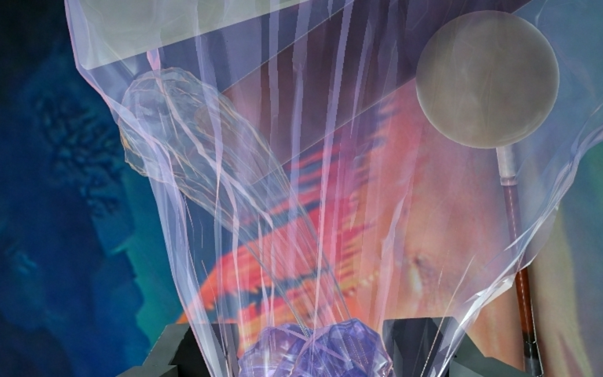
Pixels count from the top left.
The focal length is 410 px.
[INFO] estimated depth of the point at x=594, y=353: 0.275 m.
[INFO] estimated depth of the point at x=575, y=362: 0.276 m.
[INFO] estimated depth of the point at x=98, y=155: 0.246 m.
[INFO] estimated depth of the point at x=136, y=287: 0.263 m.
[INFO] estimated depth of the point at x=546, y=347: 0.274 m.
